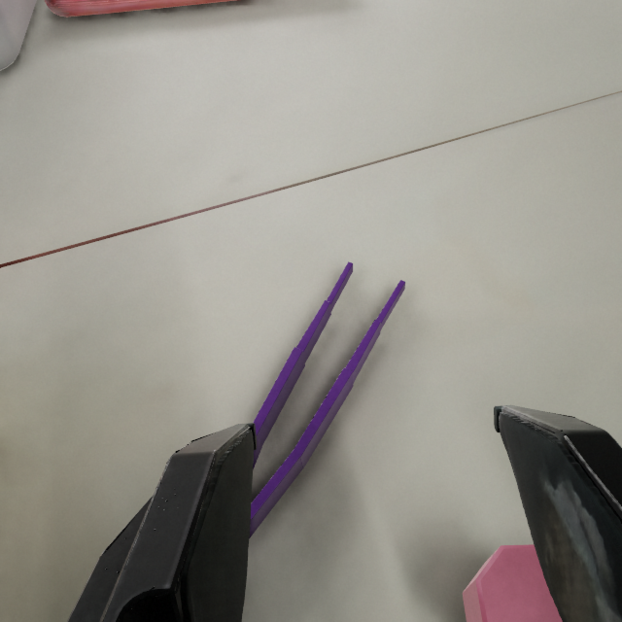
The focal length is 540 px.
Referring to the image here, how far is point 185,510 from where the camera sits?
0.069m

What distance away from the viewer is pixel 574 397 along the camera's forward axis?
8.00 inches

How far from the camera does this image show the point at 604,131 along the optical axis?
0.288m

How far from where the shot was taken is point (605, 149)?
0.280 m

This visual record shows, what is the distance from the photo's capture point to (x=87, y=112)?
334mm

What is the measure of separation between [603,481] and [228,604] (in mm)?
54

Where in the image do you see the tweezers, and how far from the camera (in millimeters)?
(259, 513), 177 millimeters

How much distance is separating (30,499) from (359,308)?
0.145m

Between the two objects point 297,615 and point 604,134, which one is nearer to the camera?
point 297,615

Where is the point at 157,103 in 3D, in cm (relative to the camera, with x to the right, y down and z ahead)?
(-9.4, -12.7, 33.4)

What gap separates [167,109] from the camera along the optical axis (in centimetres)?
32.9

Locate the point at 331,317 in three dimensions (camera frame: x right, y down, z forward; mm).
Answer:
(9, 3, 232)

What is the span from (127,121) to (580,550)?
0.325 m

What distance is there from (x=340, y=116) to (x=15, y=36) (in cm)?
23.8

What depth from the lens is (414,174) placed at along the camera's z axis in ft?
0.919

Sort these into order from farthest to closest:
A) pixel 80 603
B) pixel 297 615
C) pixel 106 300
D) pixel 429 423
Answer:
pixel 106 300, pixel 429 423, pixel 297 615, pixel 80 603

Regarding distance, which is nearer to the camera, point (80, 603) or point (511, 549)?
point (80, 603)

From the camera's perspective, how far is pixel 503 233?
0.252m
